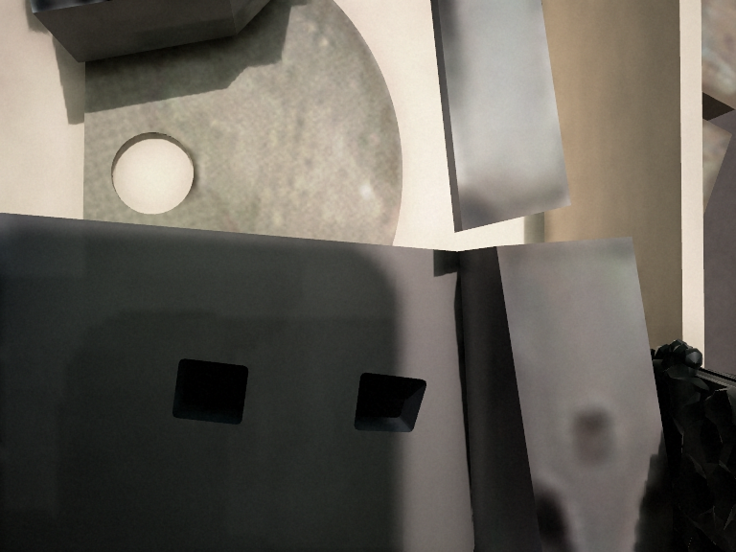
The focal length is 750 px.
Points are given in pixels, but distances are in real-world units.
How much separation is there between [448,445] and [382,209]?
7.9cm

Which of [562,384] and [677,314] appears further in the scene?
[677,314]

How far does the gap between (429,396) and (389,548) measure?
0.02m

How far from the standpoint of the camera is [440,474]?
0.08 meters

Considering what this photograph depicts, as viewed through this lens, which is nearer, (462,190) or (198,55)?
(462,190)

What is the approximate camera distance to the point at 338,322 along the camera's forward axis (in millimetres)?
76

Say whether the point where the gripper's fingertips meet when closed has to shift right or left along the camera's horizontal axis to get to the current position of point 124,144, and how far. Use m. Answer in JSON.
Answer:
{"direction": "left", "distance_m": 0.037}

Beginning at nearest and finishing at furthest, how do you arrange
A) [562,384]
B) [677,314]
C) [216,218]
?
[562,384]
[677,314]
[216,218]

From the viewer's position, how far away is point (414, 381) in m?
0.08

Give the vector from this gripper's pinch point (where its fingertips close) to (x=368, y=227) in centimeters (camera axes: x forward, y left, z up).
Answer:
(7.1, -1.1, 2.4)

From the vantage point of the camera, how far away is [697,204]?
9.9 cm

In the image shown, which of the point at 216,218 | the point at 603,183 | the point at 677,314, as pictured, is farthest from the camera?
the point at 216,218

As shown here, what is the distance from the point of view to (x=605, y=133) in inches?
4.87

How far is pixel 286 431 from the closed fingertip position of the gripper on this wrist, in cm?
0.4

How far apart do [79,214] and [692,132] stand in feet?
0.36

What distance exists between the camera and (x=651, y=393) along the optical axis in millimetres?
66

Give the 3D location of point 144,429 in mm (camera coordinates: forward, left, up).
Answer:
(73, 22, -15)

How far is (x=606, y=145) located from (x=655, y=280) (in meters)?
0.03

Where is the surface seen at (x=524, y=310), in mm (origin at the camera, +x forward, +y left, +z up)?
(65, -14, -3)

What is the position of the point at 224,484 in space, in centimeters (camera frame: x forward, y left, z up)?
(7.4, 1.4, -2.1)

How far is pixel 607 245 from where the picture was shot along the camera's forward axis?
0.07m

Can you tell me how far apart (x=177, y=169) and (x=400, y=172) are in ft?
0.14

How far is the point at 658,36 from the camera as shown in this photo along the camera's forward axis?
105 millimetres

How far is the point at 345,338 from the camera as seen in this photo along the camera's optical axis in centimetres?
7.6

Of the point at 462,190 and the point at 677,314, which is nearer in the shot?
the point at 462,190

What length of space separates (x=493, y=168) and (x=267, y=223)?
0.09m
